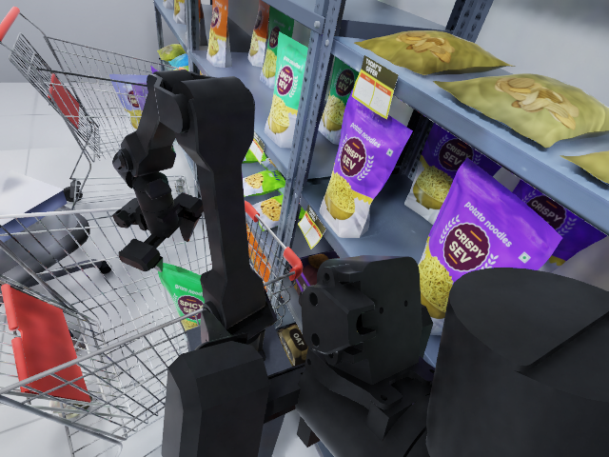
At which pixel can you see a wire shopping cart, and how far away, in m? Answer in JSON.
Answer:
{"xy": [32, 316], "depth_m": 0.726}

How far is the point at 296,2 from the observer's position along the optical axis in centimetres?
77.0

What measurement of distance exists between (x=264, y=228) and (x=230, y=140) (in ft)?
3.08

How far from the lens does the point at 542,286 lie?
0.11 metres

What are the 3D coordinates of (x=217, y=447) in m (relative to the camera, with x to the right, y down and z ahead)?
(-0.039, 0.097, 0.153)

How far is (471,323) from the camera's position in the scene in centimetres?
9.7

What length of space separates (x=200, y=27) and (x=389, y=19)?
3.995ft

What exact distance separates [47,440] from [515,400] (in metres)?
1.52

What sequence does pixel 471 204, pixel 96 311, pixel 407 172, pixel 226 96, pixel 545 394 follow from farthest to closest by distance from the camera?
pixel 96 311, pixel 407 172, pixel 471 204, pixel 226 96, pixel 545 394

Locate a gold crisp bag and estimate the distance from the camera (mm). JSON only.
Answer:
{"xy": [420, 58], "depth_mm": 608}

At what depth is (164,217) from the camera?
0.60 meters

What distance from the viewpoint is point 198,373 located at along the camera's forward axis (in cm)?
14.8

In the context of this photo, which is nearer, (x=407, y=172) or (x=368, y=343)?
(x=368, y=343)

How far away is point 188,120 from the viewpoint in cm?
32.1

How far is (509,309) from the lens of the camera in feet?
0.34

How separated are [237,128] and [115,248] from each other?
1.70 m

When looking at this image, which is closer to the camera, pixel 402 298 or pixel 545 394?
pixel 545 394

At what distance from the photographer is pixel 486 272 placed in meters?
0.12

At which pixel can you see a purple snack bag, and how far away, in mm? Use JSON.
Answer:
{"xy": [348, 208], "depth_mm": 760}

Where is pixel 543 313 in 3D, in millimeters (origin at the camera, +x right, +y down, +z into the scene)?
(70, 25, 100)
